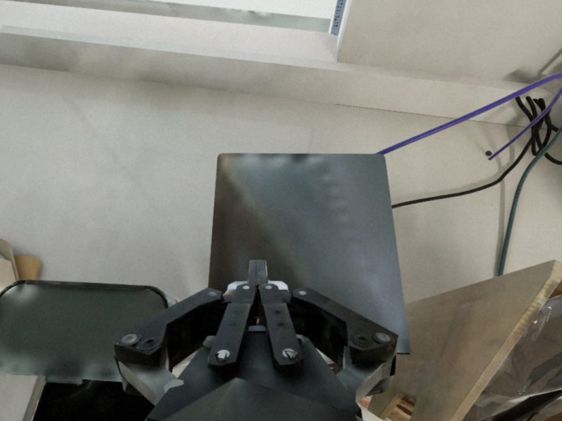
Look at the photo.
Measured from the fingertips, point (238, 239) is 0.126 m away.
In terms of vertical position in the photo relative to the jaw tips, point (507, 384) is further down.
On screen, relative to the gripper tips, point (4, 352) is lower.
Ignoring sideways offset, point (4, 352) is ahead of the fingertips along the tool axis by 0.126 m.
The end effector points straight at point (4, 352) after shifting 0.332 m to the left and 0.186 m down.
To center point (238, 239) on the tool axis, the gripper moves 0.023 m to the left and 0.025 m down.
